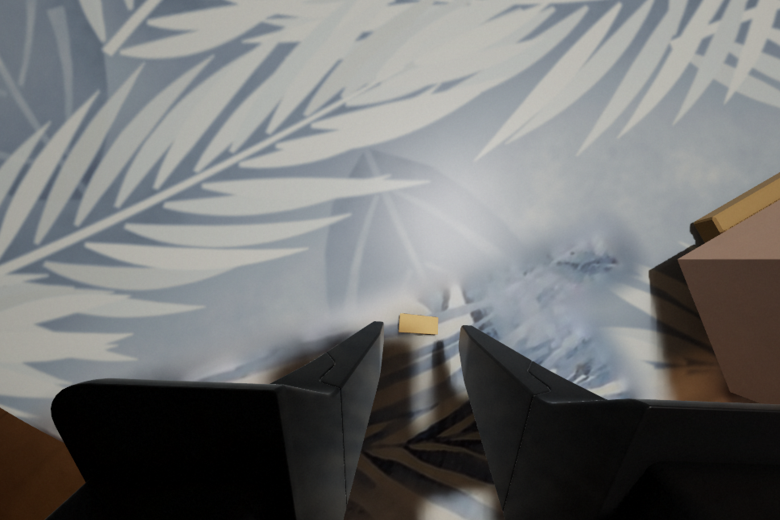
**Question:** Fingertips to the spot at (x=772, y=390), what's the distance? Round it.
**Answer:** ~17 centimetres

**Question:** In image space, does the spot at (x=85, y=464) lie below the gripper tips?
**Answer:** yes

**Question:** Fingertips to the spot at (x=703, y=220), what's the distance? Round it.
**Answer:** ~16 centimetres

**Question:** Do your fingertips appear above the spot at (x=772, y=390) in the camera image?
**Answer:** yes

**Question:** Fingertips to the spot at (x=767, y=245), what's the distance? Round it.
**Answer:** ~14 centimetres

